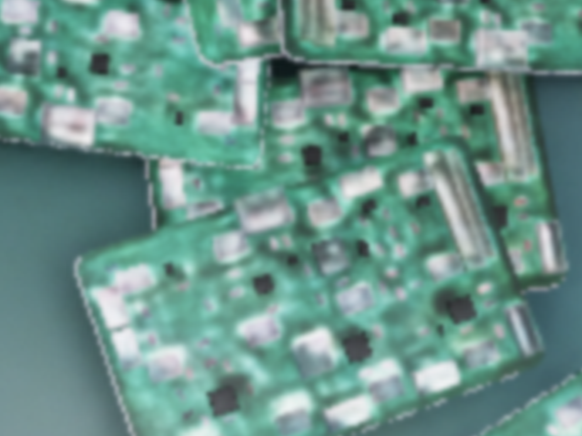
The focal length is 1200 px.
Question: what depth is the surface at <140, 204> at
No need to be exact.
Answer: 8 inches

Question: How far does the camera sit from the surface at <272, 167>? No need to be exact.
Answer: 8 inches

Question: How far back from the lens is the surface at <319, 245>? No need to be exact.
Answer: 8 inches

Question: What is the depth value of the surface at <5, 275>? No need to be exact.
Answer: 8 inches

Question: The surface at <221, 400> is how far from the camera? No need to be exact.
Answer: 8 inches

Question: the depth at the surface at <302, 312>? No need to be exact.
Answer: 8 inches

